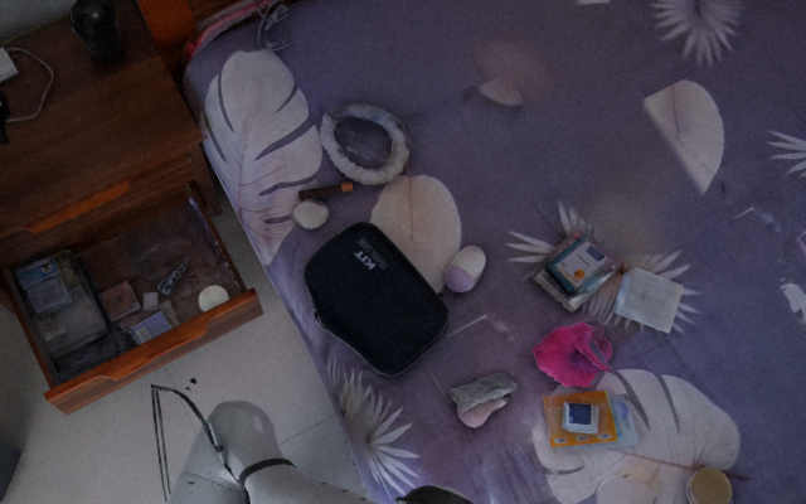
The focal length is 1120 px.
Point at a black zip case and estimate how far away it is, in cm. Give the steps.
Location: (360, 258)
Opposite edges: (321, 247), (424, 355)
Apparent size = sqrt((424 - 321)**2 + (355 - 247)**2) = 149 px
Actual size ~ 27.0 cm
Distance from the camera = focal length * actual size / apparent size = 1120 * 27.0 / 149 = 203.0 cm
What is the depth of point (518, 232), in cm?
213.8
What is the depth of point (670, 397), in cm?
204.0
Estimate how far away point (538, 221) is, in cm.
214.7
